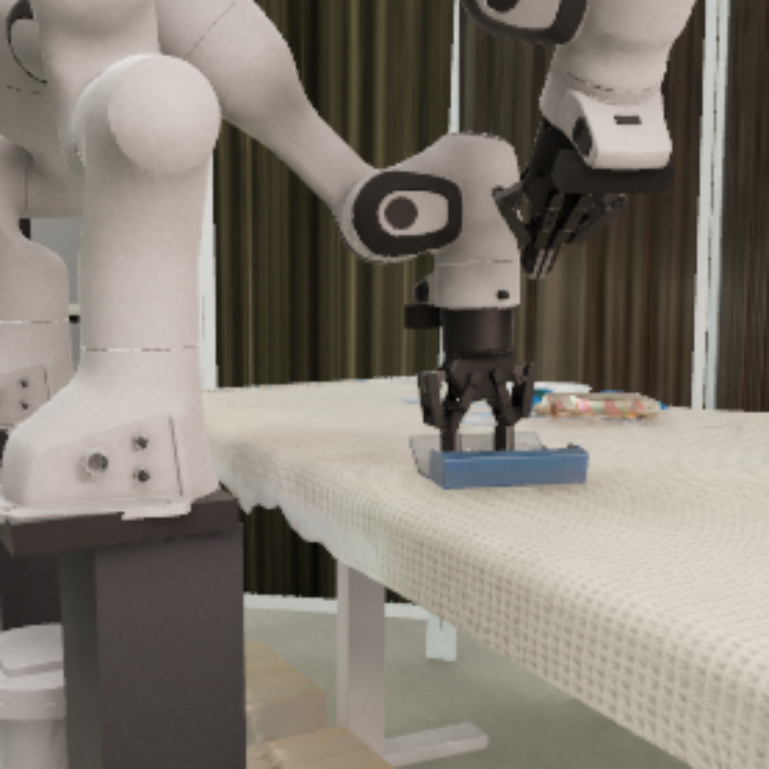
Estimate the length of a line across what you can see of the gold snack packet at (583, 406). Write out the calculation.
Real size ≈ 17.4 cm
Edges: (533, 406), (660, 406)
Size in pixels = 660 - 533 = 127 px
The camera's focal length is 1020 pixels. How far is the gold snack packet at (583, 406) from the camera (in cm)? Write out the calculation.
Distance = focal length · real size / size in pixels = 1020 · 17.4 / 127 = 139.7 cm
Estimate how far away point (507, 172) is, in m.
1.038
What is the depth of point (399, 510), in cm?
100.4
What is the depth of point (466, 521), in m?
0.930
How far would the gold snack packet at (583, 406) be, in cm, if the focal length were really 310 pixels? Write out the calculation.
Distance = focal length · real size / size in pixels = 310 · 17.4 / 127 = 42.5 cm
